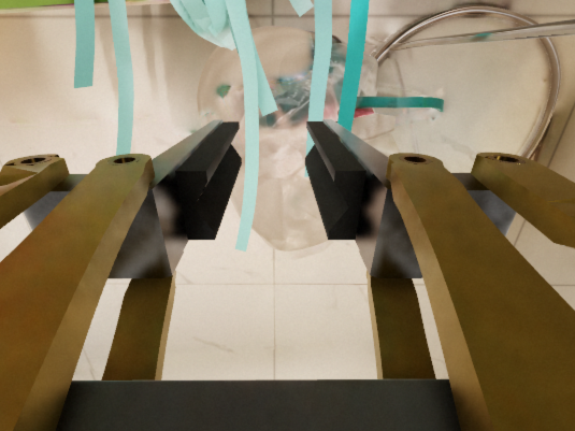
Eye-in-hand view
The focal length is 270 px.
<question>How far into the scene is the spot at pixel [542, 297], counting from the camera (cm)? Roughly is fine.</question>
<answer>2 cm</answer>
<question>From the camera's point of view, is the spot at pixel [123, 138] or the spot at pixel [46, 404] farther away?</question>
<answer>The spot at pixel [123, 138]</answer>
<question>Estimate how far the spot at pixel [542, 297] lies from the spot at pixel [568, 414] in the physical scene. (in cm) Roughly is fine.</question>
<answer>1 cm</answer>
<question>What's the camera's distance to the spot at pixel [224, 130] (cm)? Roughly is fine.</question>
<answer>11 cm</answer>
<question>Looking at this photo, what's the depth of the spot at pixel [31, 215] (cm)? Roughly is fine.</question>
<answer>5 cm</answer>
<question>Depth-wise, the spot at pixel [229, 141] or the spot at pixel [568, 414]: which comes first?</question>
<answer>The spot at pixel [568, 414]</answer>
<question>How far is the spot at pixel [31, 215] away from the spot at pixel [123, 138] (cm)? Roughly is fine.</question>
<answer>25 cm</answer>
